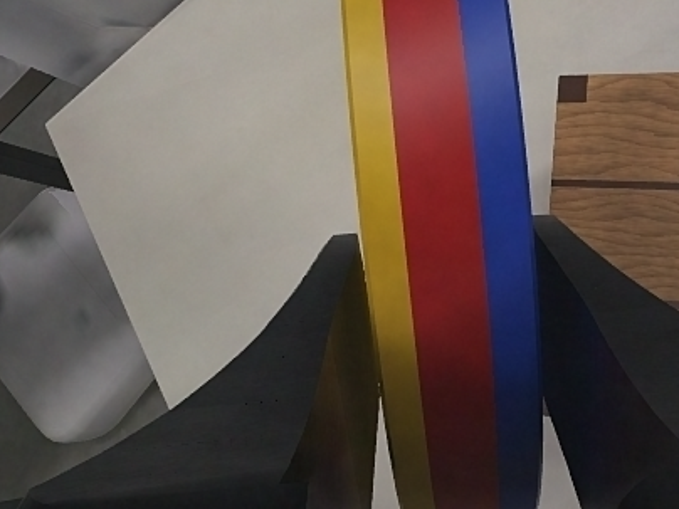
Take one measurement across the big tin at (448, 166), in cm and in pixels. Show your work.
Actual size ≈ 2.0 cm
Edges: (354, 176), (527, 158)
Size in the image = √((527 − 354)² + (176 − 158)²) = 174 px
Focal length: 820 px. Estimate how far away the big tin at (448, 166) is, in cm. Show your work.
Distance from the camera = focal length × actual size / size in the image = 820 × 2.0 / 174 = 9.4 cm
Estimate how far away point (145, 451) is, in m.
0.07
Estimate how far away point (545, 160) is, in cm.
43.0
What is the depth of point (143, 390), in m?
1.34
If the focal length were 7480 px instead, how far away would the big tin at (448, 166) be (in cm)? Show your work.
Distance from the camera = focal length × actual size / size in the image = 7480 × 2.0 / 174 = 86.0 cm
